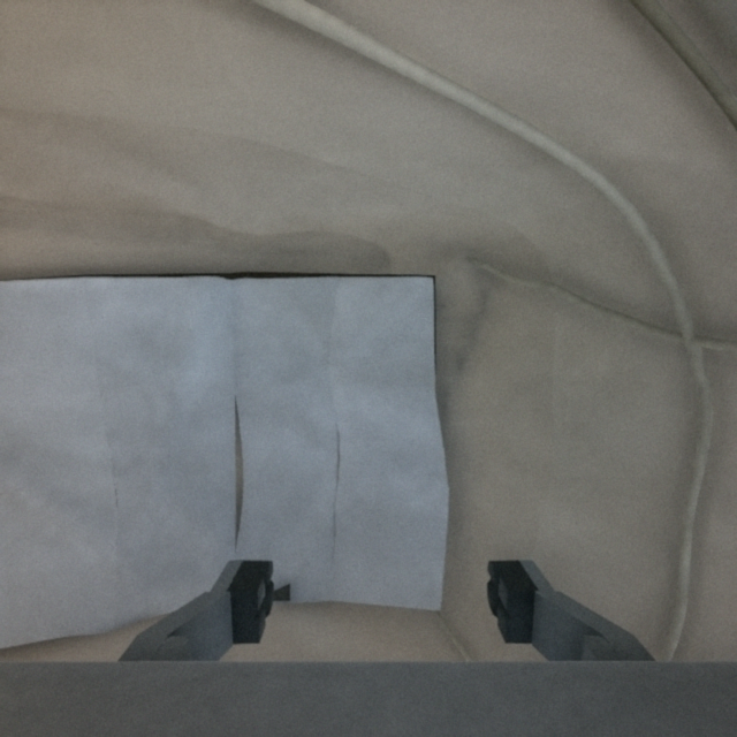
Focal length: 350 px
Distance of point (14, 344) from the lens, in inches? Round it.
6
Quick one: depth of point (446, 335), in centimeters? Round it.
17
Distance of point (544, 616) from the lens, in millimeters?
104
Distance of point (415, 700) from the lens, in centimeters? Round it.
7
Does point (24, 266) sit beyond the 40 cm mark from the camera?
no
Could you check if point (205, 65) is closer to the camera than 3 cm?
no
